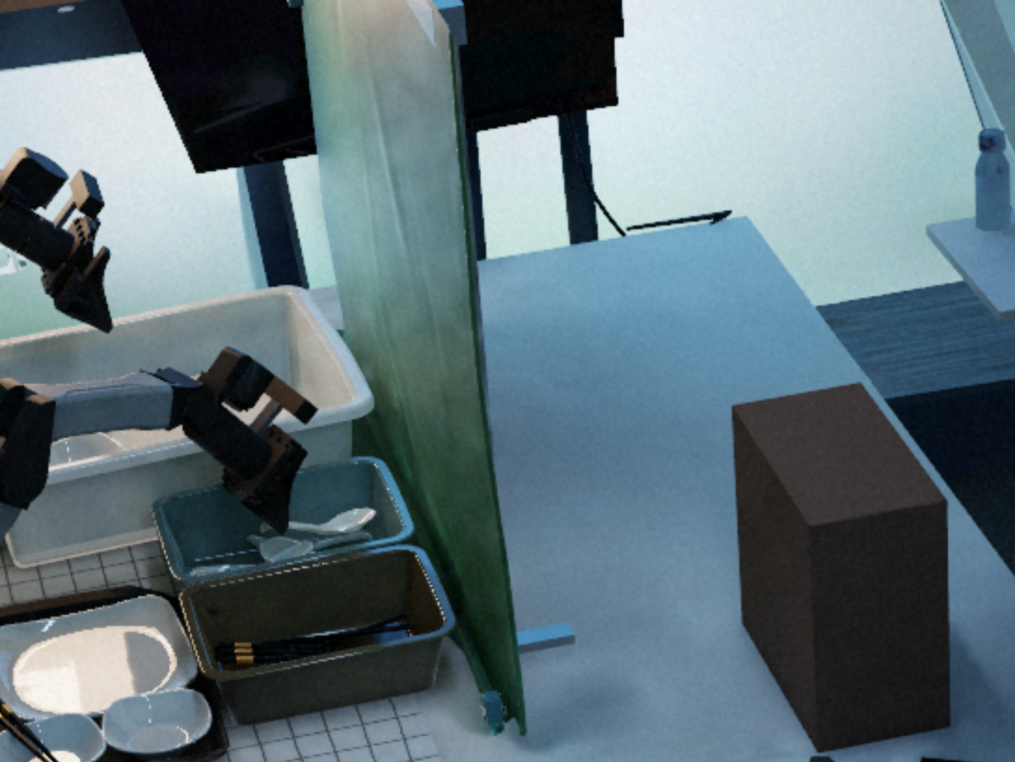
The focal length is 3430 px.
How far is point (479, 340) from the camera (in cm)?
392.5
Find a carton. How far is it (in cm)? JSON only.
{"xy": [872, 667], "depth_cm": 385.9}
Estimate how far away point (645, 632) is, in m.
4.149
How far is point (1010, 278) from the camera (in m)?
5.368
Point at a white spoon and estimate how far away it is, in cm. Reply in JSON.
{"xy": [352, 524], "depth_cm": 432.4}
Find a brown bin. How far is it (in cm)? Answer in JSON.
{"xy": [399, 574], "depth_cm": 418.6}
